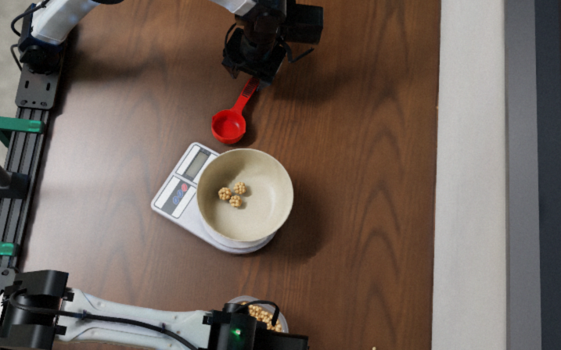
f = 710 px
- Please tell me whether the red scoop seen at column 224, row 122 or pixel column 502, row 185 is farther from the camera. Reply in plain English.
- The red scoop seen at column 224, row 122 is deeper.
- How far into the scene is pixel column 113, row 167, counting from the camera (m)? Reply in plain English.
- Looks like 1.33m.
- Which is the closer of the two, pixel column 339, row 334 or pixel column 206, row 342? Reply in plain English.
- It looks like pixel column 206, row 342 is nearer.
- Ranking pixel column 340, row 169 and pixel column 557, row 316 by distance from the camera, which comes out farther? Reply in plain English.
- The more distant is pixel column 340, row 169.
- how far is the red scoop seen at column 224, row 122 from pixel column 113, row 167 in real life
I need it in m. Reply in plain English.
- 0.23m
